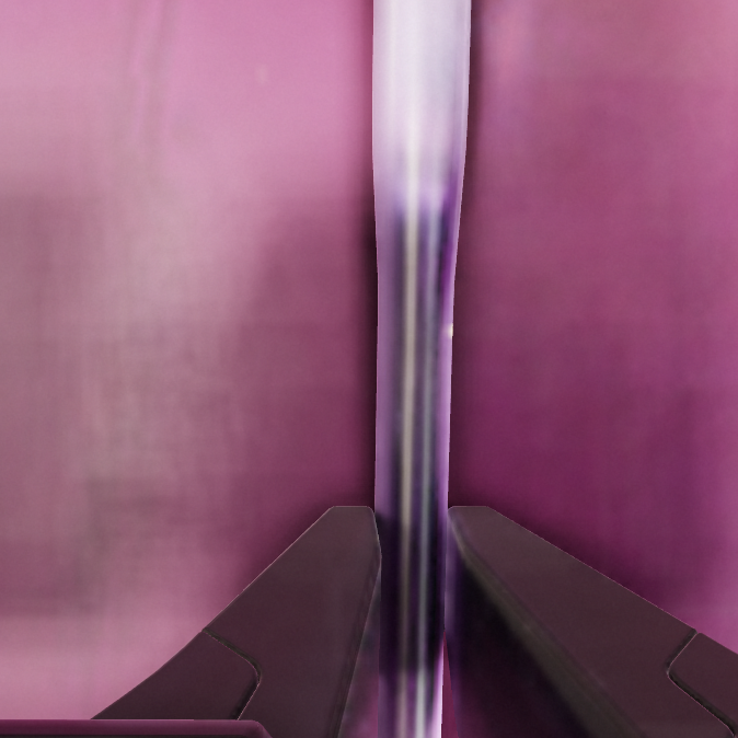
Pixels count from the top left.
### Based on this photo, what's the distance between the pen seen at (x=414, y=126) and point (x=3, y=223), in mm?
I'd say 39 mm.

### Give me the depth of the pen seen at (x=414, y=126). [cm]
The camera is 9.7 cm from the pen seen at (x=414, y=126).

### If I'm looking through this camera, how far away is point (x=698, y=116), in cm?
10.6 cm from the camera.

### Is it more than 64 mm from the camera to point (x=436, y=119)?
Yes

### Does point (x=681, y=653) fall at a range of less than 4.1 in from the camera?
Yes

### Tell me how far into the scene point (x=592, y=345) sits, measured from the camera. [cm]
10.9 cm or so.

